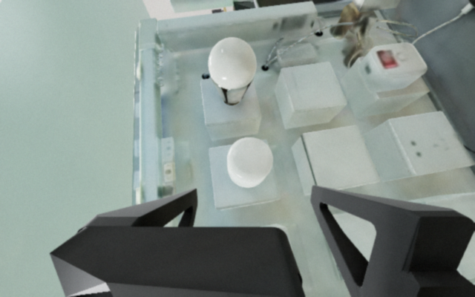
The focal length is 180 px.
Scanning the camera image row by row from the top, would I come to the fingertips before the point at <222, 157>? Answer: no
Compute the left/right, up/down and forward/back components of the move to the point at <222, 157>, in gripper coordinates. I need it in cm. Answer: 3.4 left, 1.1 down, 11.6 forward
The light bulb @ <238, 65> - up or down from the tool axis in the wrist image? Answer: up
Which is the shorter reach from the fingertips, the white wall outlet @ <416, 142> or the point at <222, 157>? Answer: point at <222, 157>
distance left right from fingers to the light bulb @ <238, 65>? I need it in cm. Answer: 1.2 left
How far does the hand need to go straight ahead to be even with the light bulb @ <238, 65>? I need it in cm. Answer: 9.1
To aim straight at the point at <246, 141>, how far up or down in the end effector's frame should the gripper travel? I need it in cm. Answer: 2.9 up
